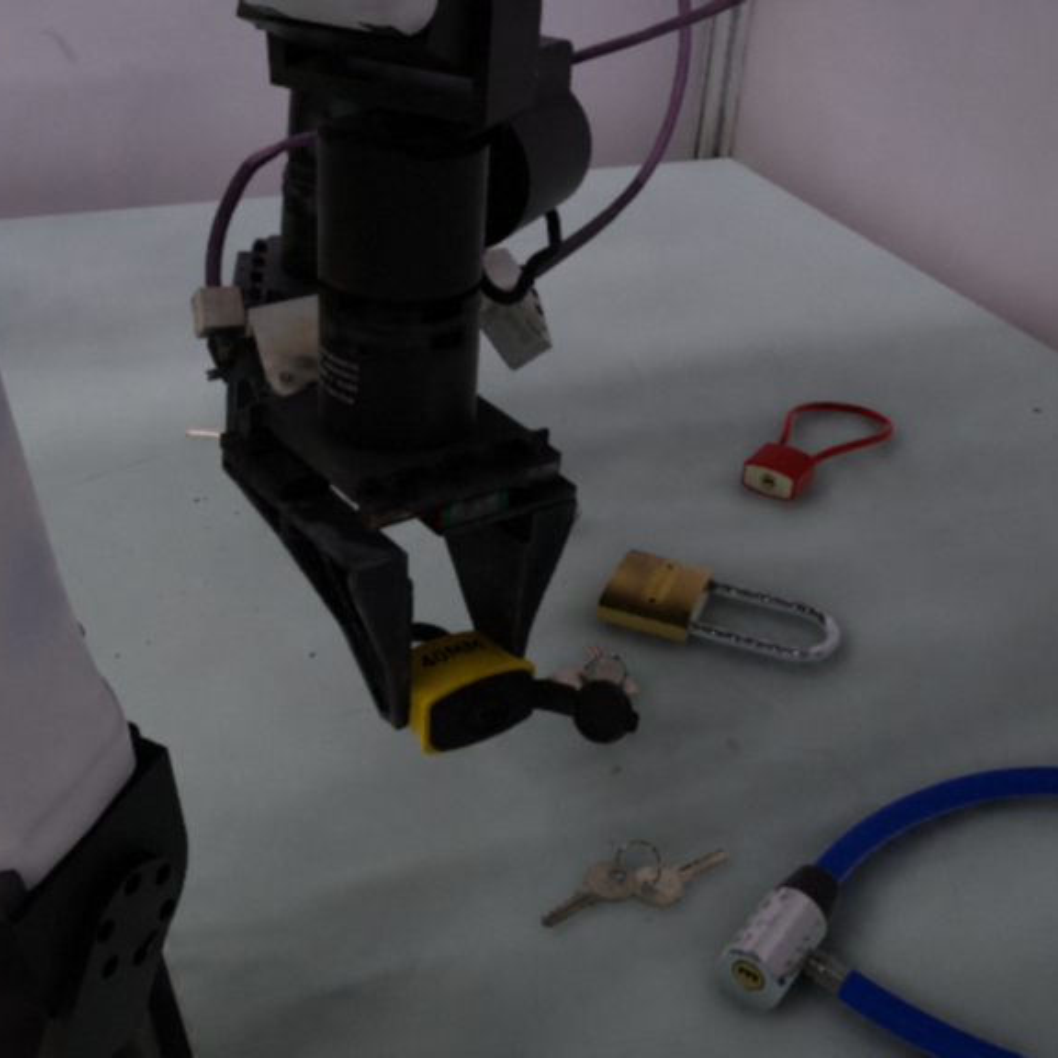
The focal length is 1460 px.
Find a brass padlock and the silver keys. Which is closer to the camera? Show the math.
Brass padlock: at (641, 599), depth ~ 71.2 cm
Silver keys: at (608, 888), depth ~ 56.4 cm
Compare the depths: 56.4 < 71.2
Answer: silver keys
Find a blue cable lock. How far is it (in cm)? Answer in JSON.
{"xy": [755, 967], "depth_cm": 51.0}
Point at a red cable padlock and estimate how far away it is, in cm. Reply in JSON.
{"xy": [772, 461], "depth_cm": 82.8}
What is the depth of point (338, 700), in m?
0.658
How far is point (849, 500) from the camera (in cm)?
83.5
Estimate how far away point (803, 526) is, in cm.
80.8
